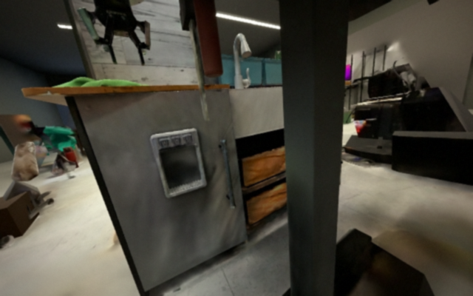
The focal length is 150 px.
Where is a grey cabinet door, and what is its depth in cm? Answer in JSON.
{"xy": [179, 230], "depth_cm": 41.1}
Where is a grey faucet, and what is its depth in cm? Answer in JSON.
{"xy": [244, 51], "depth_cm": 54.3}
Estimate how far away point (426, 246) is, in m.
0.469
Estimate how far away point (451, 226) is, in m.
0.527
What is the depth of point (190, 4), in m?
0.201
